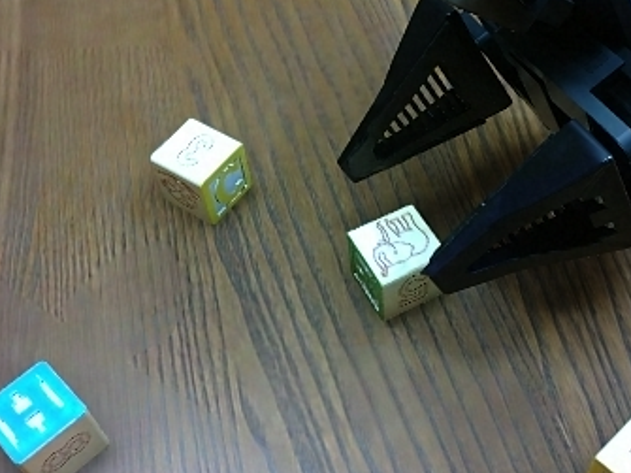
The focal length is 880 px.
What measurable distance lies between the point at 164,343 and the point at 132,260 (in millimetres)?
47

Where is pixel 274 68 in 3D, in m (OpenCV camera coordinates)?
(-0.022, -0.088, 0.462)

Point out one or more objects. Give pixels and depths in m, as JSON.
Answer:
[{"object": "cube", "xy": [383, 276], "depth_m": 0.342}]

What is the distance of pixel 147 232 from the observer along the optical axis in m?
0.40

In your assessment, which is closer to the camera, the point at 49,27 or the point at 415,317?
the point at 415,317

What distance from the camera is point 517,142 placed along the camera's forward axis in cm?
41.7

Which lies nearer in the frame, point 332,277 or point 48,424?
point 48,424

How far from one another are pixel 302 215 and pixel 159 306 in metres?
0.08

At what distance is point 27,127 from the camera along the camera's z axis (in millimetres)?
452

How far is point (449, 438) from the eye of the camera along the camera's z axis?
33.1 cm

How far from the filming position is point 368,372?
1.152ft

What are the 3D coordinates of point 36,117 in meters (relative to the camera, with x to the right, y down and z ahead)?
(-0.142, -0.061, 0.456)

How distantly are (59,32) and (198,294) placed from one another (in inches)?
7.90

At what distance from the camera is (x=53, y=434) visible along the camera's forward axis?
314mm

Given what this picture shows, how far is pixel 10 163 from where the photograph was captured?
438 millimetres

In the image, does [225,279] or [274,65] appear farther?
[274,65]

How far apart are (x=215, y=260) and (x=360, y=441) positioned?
0.355 feet

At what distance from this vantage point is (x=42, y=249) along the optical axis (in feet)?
1.32
